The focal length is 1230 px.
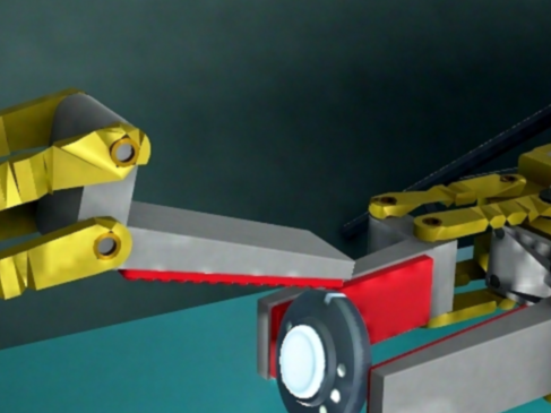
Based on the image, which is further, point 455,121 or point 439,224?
point 455,121

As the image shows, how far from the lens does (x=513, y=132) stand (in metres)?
1.381

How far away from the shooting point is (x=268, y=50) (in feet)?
5.686

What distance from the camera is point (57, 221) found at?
0.260m

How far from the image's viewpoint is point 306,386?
0.994 ft

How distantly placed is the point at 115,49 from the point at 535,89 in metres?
0.682

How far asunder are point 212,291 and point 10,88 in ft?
1.158

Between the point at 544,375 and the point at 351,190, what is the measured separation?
1349mm

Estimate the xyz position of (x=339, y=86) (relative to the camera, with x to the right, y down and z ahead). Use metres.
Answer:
(0.092, -0.171, 1.754)

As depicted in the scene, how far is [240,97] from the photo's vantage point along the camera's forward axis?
1.670 meters

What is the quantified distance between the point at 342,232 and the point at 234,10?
365mm

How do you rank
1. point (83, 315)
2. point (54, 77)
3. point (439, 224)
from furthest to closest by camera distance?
point (54, 77), point (83, 315), point (439, 224)

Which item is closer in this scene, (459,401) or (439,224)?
(459,401)

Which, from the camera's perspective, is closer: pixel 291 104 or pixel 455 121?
pixel 291 104

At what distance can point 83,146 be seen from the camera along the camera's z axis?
0.241 m

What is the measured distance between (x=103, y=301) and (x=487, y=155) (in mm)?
475

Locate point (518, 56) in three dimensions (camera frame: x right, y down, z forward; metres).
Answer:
(0.384, -0.238, 1.941)

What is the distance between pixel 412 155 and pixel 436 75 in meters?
0.166

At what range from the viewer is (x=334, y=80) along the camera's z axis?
1755 millimetres

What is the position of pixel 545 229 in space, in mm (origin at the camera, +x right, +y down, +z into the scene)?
(81, 7, 368)

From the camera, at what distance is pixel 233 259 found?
0.271 metres

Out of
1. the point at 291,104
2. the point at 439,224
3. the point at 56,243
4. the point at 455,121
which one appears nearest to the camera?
the point at 56,243

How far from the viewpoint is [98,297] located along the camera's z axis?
1.437m
